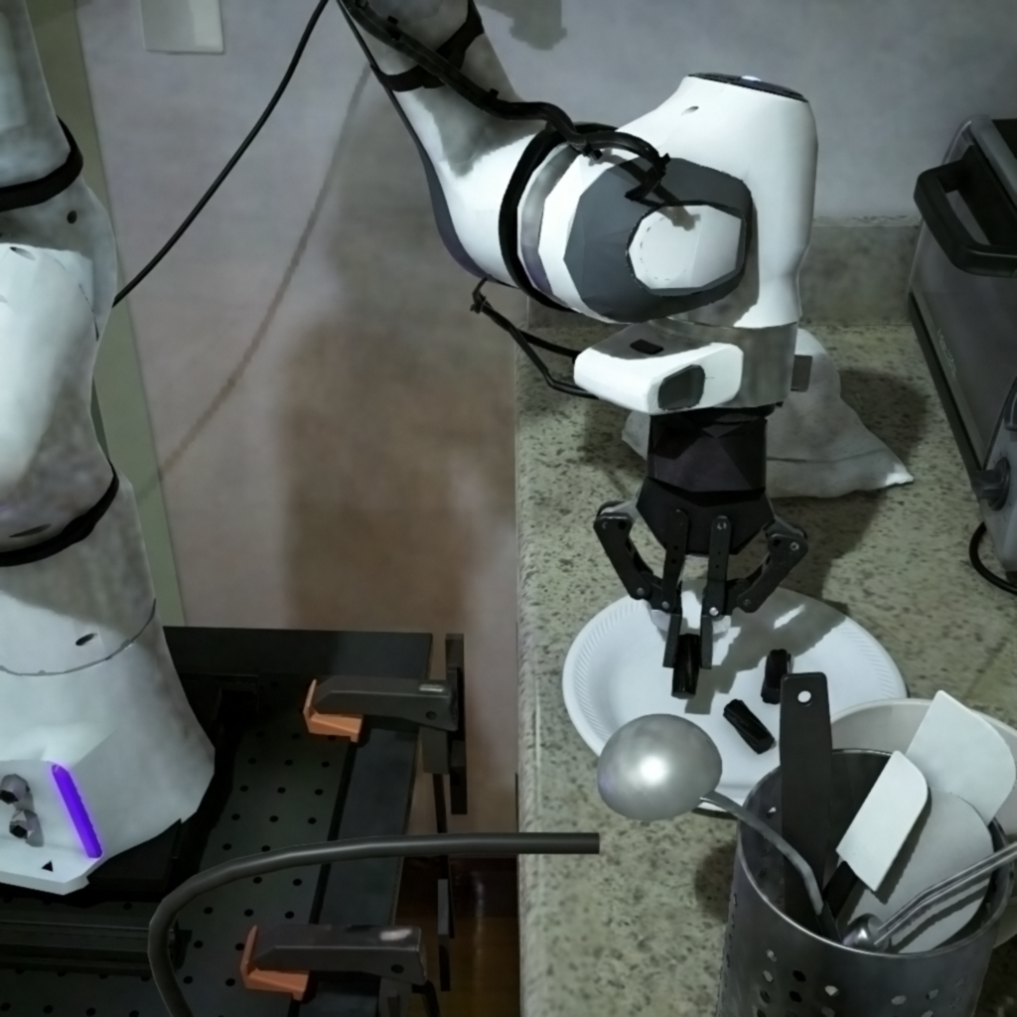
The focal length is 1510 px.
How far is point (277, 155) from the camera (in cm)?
132.6
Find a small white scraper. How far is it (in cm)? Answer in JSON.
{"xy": [905, 791], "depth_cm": 68.1}
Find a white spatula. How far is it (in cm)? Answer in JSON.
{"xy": [944, 751], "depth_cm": 66.7}
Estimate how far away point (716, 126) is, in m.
0.794
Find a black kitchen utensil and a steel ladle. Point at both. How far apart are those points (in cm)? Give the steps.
Black kitchen utensil: pixel (801, 775), depth ≈ 68.6 cm
Steel ladle: pixel (671, 751), depth ≈ 66.5 cm
Difference in the image plane ≈ 6.3 cm
Depth difference = 68.6 − 66.5 = 2.1 cm
Straight-line distance = √(difference in the image plane² + depth difference²) = √(6.3² + 2.1²) = 6.6 cm
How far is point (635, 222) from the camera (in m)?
0.758
